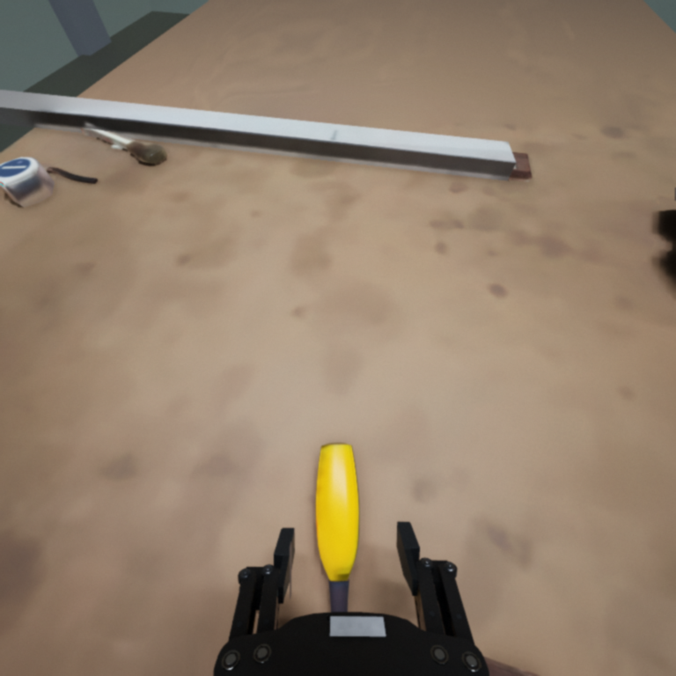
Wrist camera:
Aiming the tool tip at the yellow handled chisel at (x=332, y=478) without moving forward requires 0.008 metres to the left and 0.005 metres up.
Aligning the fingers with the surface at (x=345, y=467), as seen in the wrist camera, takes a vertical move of 0.010 metres up.
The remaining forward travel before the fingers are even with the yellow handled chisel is 0.052 metres.
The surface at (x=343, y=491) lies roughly 0.047 metres from the fingertips.
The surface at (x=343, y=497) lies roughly 0.045 metres from the fingertips.
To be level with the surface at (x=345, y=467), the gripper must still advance 0.057 metres.
